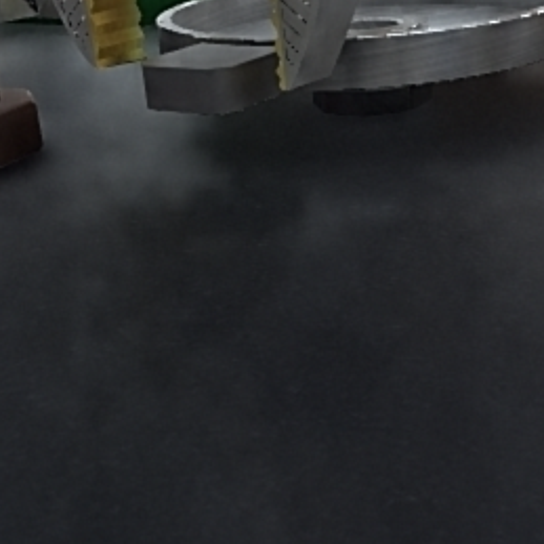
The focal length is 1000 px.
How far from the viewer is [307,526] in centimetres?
11.1

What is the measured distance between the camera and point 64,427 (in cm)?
13.6

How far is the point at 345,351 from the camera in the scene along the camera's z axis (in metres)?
0.15

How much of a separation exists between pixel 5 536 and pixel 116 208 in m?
0.11

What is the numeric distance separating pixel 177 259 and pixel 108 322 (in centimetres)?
2.6

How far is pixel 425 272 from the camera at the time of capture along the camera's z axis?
171 millimetres

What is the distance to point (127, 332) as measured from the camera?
161 millimetres

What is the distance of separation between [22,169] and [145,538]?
0.16m

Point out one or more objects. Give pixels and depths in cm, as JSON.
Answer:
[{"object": "lid", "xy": [471, 11], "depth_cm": 30.6}]

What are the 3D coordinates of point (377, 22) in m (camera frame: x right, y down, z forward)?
(0.030, -0.072, 0.284)

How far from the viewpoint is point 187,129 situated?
276 millimetres

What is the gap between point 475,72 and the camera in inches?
8.92

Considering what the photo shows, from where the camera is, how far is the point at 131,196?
0.23 m

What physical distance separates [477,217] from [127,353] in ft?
0.25

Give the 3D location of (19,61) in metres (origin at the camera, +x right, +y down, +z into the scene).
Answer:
(-0.099, -0.083, 0.398)
